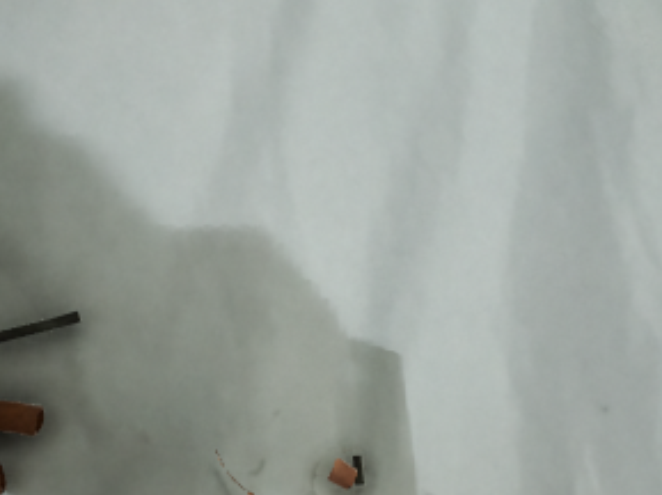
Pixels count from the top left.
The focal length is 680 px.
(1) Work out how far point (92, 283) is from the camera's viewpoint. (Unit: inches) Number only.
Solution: 7.8
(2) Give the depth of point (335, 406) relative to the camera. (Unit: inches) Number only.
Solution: 7.5
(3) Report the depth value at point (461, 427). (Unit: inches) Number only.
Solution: 7.6
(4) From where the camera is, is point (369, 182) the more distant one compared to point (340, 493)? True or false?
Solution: True
